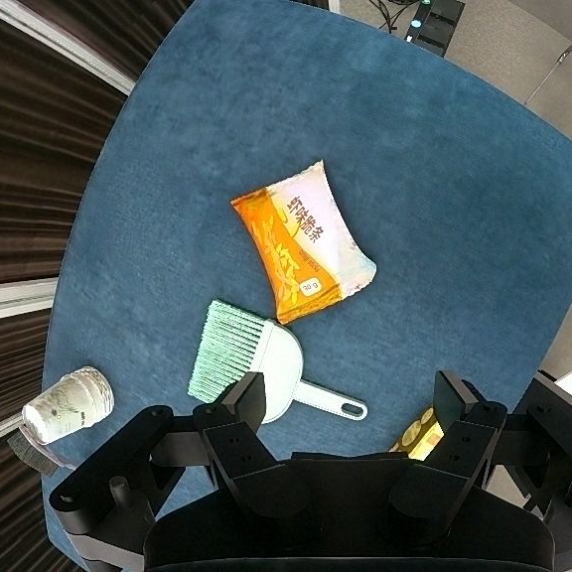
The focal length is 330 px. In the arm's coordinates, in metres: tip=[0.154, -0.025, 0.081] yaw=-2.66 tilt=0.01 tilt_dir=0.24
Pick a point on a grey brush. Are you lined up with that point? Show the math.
Grey brush: pixel (33, 454)
Going straight down, the gripper lands at: (351, 315)
Gap right in the image ≈ -0.348 m
Gap up in the image ≈ -0.142 m
Image right, in the arm's axes = (cos(yaw), sin(yaw)) = (cos(-2.66), sin(-2.66)) = (-0.886, -0.463)
Image up, in the arm's axes = (-sin(yaw), cos(yaw)) = (0.463, -0.886)
Move = gap right × image right + gap up × image up = -0.348 × (-0.886, -0.463) + (-0.142) × (0.463, -0.886) = (0.243, 0.287) m
Target = tip + move = (0.154, -0.025) + (0.243, 0.287) = (0.397, 0.262) m
Distance to move = √(0.243² + 0.287²) = 0.376 m
Lined up (within 0.02 m)? 0.376 ≥ 0.02, so no
